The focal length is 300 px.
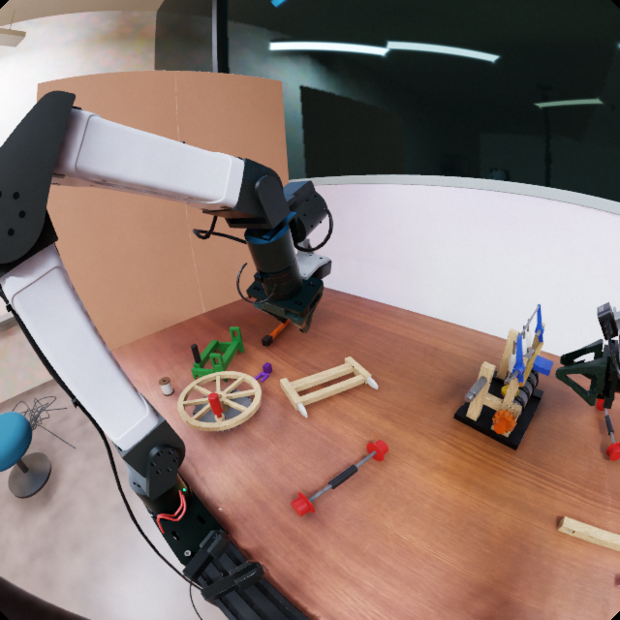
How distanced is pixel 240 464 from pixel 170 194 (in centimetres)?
37.6

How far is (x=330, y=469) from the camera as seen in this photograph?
0.39m

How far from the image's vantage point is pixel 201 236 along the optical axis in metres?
0.38

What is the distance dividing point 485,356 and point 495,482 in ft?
1.13

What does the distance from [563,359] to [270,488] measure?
0.48 m

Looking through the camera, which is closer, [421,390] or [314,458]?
[314,458]

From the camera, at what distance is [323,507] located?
1.079 ft

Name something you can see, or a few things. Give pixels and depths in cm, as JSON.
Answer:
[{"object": "wheelset", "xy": [373, 449], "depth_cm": 38.9}, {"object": "wheel", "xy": [203, 418], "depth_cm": 46.8}, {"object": "blue bracket", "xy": [542, 366], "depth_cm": 35.2}]

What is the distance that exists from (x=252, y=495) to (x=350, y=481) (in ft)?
0.45

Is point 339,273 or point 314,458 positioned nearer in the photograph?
point 314,458

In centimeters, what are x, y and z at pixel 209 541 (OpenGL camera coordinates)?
(-11.4, -26.2, -25.3)

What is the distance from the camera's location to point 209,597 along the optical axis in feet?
0.62

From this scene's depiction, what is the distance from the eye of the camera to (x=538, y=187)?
0.48 metres

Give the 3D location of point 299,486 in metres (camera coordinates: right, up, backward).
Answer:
(-0.014, -0.244, -0.361)

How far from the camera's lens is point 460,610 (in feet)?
0.55

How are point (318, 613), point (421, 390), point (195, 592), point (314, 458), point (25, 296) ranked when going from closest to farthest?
point (25, 296) → point (318, 613) → point (314, 458) → point (421, 390) → point (195, 592)

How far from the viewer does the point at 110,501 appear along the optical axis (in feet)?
3.05

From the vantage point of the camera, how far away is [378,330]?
0.75 meters
